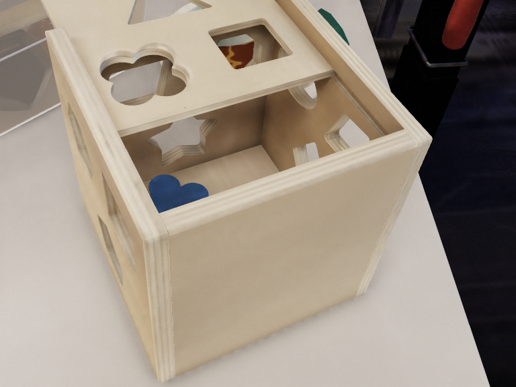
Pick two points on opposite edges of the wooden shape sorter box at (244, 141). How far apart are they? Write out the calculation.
Real span ≈ 18.7 cm
Endpoints: (190, 11), (317, 313)
Apparent span = √((317 - 190)² + (313 - 11)²) = 328 px
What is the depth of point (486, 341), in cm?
121.2
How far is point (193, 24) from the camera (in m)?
0.335
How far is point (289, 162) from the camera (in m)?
0.408
